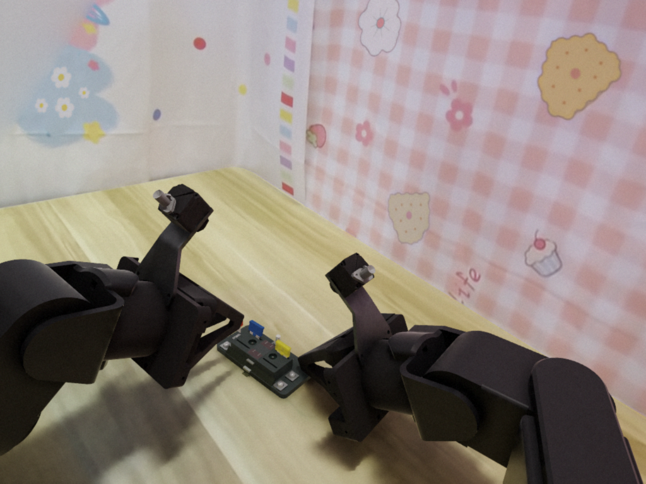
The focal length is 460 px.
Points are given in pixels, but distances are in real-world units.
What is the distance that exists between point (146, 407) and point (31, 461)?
0.09 metres

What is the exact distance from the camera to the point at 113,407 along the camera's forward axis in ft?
1.35

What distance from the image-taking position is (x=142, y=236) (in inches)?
26.40

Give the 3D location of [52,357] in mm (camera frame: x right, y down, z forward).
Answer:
(-154, 66, 263)

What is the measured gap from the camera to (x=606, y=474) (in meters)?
0.23

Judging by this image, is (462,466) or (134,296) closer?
(134,296)

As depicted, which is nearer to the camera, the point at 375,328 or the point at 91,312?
the point at 91,312

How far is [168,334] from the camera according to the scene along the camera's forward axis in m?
0.34

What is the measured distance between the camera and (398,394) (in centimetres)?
34.7

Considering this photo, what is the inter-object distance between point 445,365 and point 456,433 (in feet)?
0.15

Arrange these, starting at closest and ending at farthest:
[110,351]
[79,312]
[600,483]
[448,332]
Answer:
[600,483], [79,312], [110,351], [448,332]

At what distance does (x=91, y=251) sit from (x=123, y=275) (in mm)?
350

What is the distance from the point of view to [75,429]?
38.8 centimetres

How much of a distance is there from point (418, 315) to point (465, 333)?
8.37 inches

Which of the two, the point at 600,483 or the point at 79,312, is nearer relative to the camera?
the point at 600,483

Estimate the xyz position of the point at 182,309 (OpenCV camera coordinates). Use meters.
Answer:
(-0.101, 0.048, 0.332)

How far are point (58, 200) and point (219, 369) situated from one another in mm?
470

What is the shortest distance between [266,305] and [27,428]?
0.993 feet

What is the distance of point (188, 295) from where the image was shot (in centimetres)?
33.9

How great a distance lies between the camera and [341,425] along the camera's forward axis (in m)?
0.37

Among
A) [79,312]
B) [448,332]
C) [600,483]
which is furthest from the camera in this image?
[448,332]

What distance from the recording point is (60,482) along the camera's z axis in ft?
1.14

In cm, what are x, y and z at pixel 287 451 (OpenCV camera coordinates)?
(-3.0, 17.6, 38.8)
